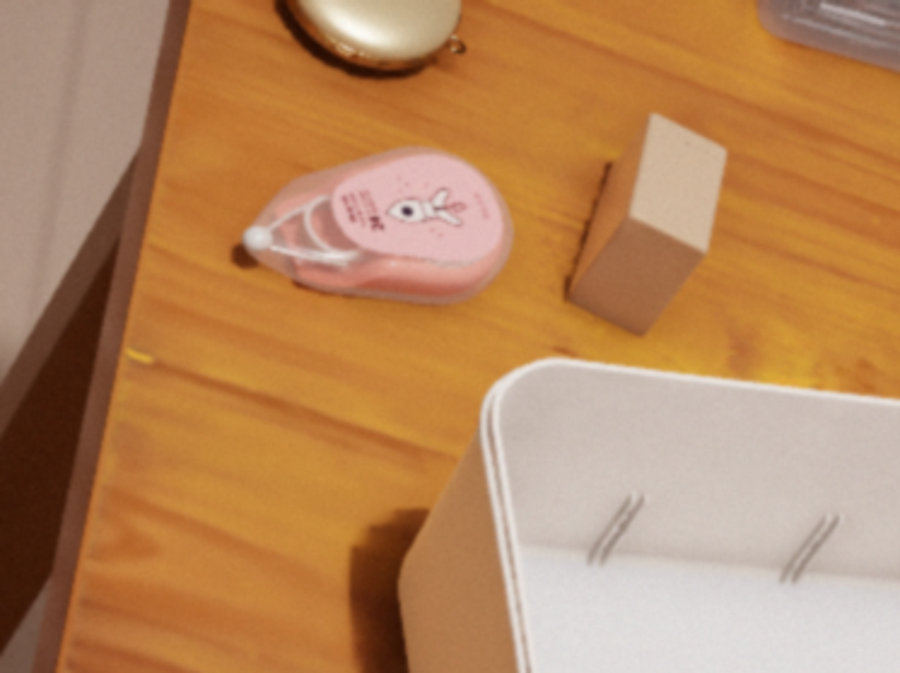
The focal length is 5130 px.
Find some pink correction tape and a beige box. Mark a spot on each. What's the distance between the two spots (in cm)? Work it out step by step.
Pink correction tape: pixel (411, 242), depth ~ 144.8 cm
Beige box: pixel (650, 242), depth ~ 145.4 cm
Difference across the image ~ 6.7 cm
Depth difference = 145.4 - 144.8 = 0.6 cm
Total distance = sqrt(difference across the image**2 + depth difference**2) = sqrt(6.7**2 + 0.6**2) = 6.7 cm
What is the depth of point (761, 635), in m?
1.443
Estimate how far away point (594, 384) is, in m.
1.361
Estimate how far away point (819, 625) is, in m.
1.454
